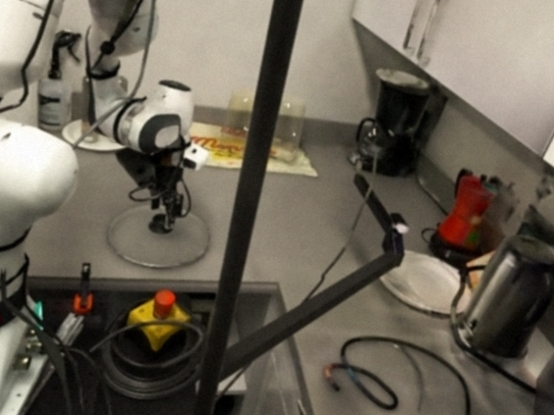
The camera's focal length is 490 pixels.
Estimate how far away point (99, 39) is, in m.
0.833
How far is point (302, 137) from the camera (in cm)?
186.9
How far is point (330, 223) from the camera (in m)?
1.429
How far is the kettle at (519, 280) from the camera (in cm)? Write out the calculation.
Actual span ≈ 25.9 cm
Opposite edges: (485, 350), (539, 240)
Span in pixels = √((539 − 485)² + (350 − 240)²) = 123 px
Depth = focal length × actual span ÷ span in pixels = 490 × 25.9 ÷ 123 = 103.2 cm
